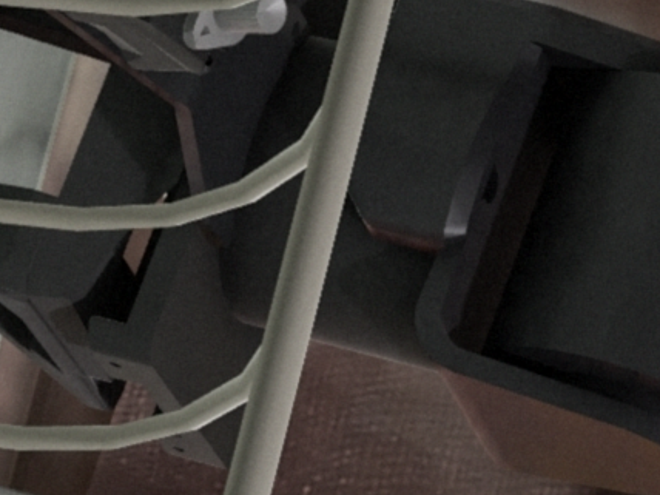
Kindly provide the distance between point (x=521, y=22) and point (x=289, y=303). I need it in centimetres.
Answer: 44.8 cm
Please report the distance between the lens and point (x=633, y=414). I need it in centimetres.
Answer: 101.8 cm
How far is point (x=481, y=474) from me, looking through this camera? I need it in centimetres.
Answer: 152.5 cm
Find the distance between point (x=117, y=245) and the camera. I need it in centimetres.
Answer: 104.5 cm
What's the depth to point (x=521, y=22)? I need it in centimetres.
Answer: 104.3 cm
What's the length of the vector from point (x=429, y=270) to point (x=633, y=414)? I need it in centimetres.
Answer: 4.8 cm
Point (x=289, y=303) is how far from the camera? I need it in centimetres.
Answer: 60.0 cm
